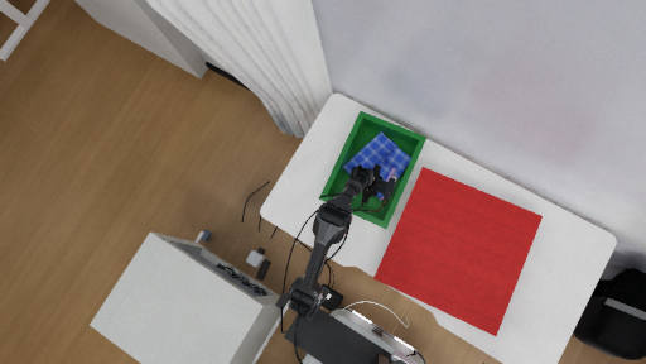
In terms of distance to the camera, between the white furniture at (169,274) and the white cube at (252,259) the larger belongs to the white cube.
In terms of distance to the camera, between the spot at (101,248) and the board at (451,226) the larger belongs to the spot at (101,248).
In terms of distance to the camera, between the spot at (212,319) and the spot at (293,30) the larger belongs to the spot at (212,319).
